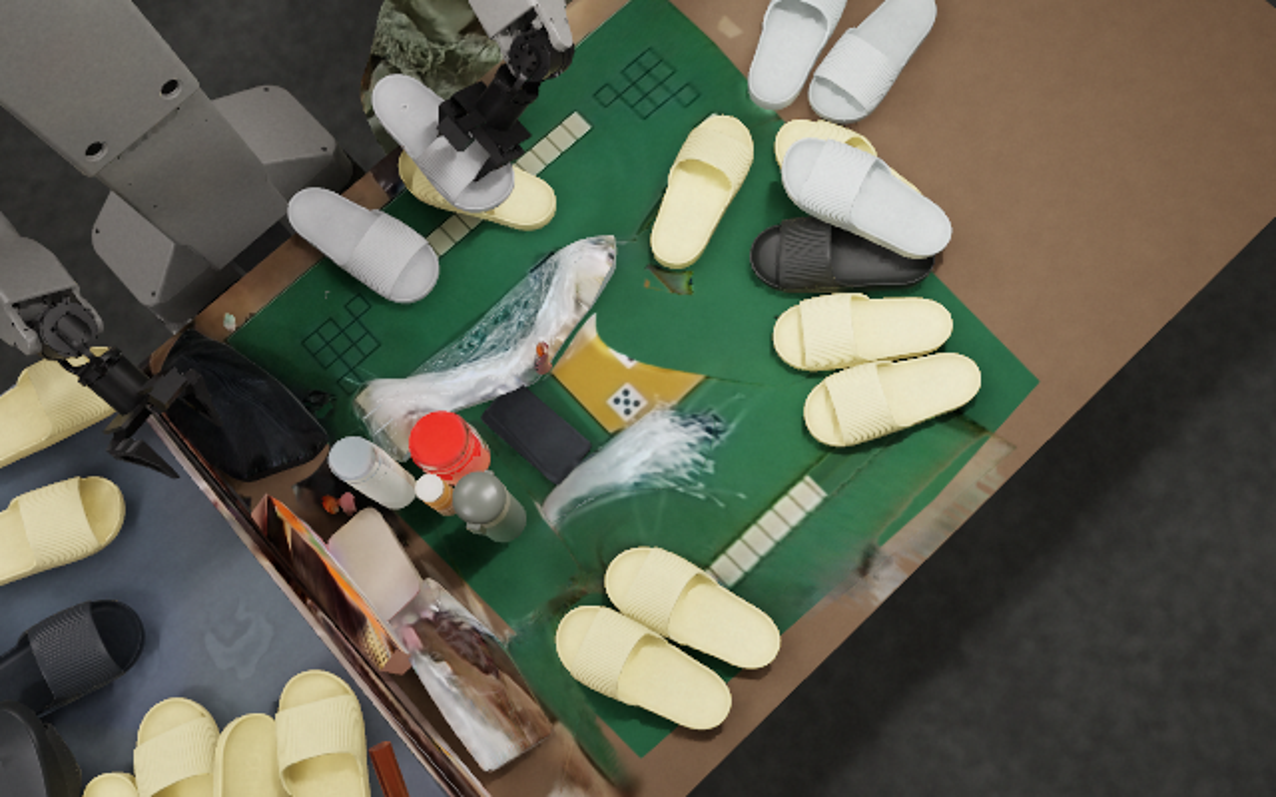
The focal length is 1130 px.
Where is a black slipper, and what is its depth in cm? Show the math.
Pixel: (80, 654)
Opposite edges: (49, 617), (87, 693)
Apparent size = sqrt((87 - 49)^2 + (693 - 617)^2) = 85 px
Actual size ≈ 10.8 cm
Distance = focal length * actual size / apparent size = 1130 * 10.8 / 85 = 143.6 cm
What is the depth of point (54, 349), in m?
1.343
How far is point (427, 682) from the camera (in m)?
1.507
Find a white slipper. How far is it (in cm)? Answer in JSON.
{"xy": [379, 242], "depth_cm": 166.4}
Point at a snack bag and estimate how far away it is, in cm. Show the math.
Pixel: (333, 578)
Opposite edges: (261, 499), (405, 671)
Apparent size = sqrt((405 - 261)^2 + (671 - 499)^2) = 224 px
Actual size ≈ 30.4 cm
Distance = focal length * actual size / apparent size = 1130 * 30.4 / 224 = 153.4 cm
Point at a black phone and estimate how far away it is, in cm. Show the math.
Pixel: (543, 443)
Opposite edges: (496, 398), (575, 466)
Apparent size = sqrt((575 - 496)^2 + (466 - 398)^2) = 104 px
Actual size ≈ 15.6 cm
Distance = focal length * actual size / apparent size = 1130 * 15.6 / 104 = 169.5 cm
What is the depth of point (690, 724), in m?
1.515
